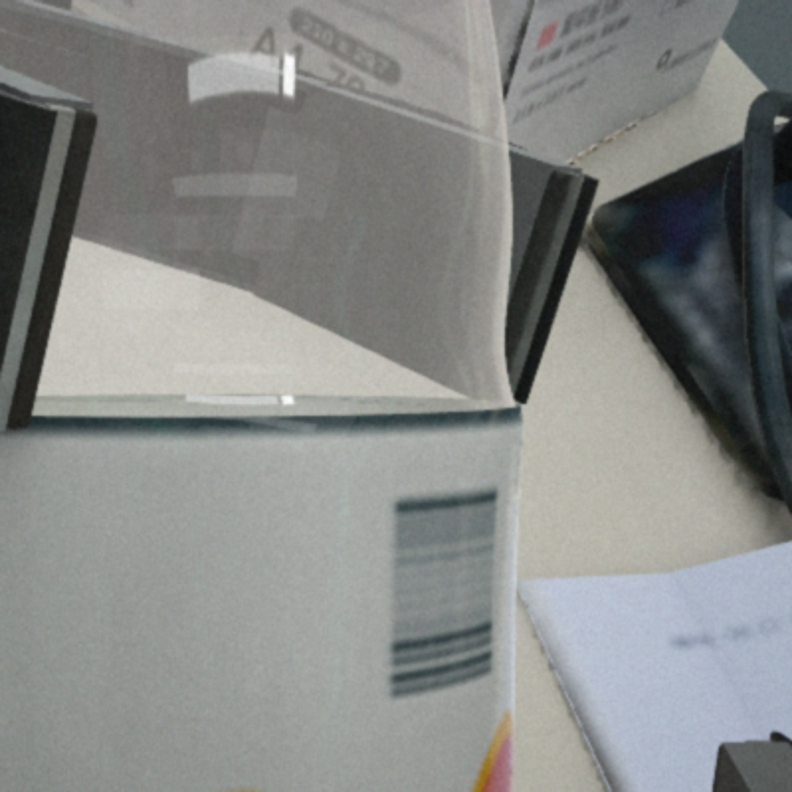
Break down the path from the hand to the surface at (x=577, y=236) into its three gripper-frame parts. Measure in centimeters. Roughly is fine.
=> Approximately 4 centimetres to the right, 5 centimetres up and 2 centimetres forward.
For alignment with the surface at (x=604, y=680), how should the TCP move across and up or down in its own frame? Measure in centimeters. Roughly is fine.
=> The sideways and vertical offset from the gripper's axis to the surface at (x=604, y=680) is 13 centimetres to the right and 16 centimetres down.
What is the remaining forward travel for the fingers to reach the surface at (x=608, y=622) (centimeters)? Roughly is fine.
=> Looks like 30 centimetres.
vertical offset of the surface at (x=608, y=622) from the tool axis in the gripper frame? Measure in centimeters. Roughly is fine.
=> For the arm to point straight at the surface at (x=608, y=622), its up/down shift in the tool frame is 15 centimetres down.
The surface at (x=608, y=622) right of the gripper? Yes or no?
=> Yes
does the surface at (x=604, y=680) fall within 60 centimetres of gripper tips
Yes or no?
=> Yes
